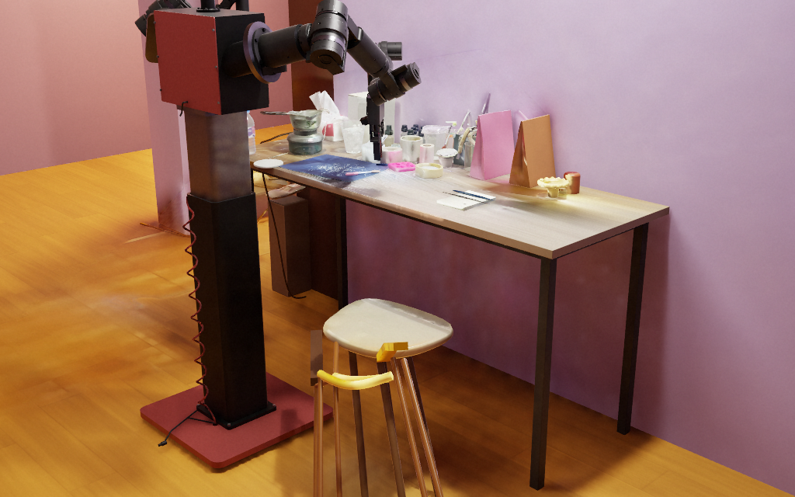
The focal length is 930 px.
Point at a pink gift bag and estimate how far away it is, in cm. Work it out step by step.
Location: (486, 165)
Edge pixels: (489, 179), (499, 111)
Span in the image = √((499 - 489)² + (179 - 111)²) = 69 px
Actual span ≈ 22.1 cm
Distance = focal length × actual span / span in the image = 930 × 22.1 / 69 = 297.9 cm
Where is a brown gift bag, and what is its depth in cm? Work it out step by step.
Location: (538, 129)
Edge pixels: (526, 119), (533, 187)
Span in the image = √((533 - 526)² + (187 - 119)²) = 68 px
Actual span ≈ 21.2 cm
Distance = focal length × actual span / span in the image = 930 × 21.2 / 68 = 289.9 cm
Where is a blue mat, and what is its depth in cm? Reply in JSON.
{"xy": [320, 166], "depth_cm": 317.6}
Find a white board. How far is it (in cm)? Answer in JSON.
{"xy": [456, 203], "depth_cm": 272.6}
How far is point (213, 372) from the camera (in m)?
2.94
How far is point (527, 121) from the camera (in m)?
2.89
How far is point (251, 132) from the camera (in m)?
3.32
